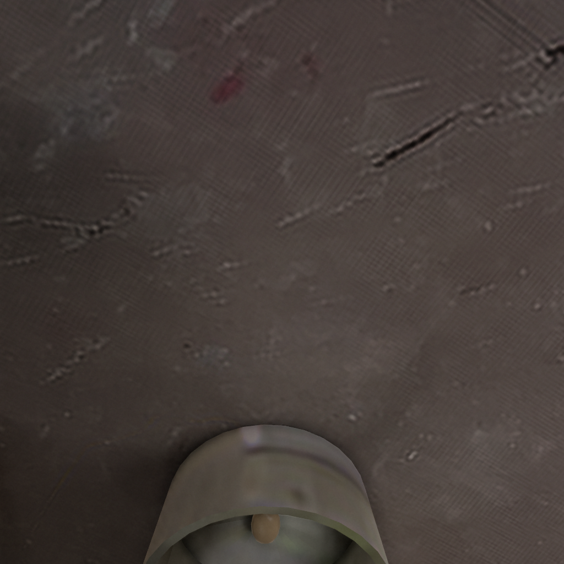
In this image, the depth of the point at (155,450) is roughly 11.0 centimetres.
In this image, the depth of the point at (409,370) is roughly 10.5 centimetres.
In camera coordinates, the point at (486,32) has a depth of 8.4 centimetres.
In this image, the depth of the point at (204,277) is roughly 9.8 centimetres.
From the viewpoint of this photo, the point at (208,424) is 10.8 centimetres away.
A straight line from the point at (431,463) to the point at (409,370) would be 2.3 centimetres long.
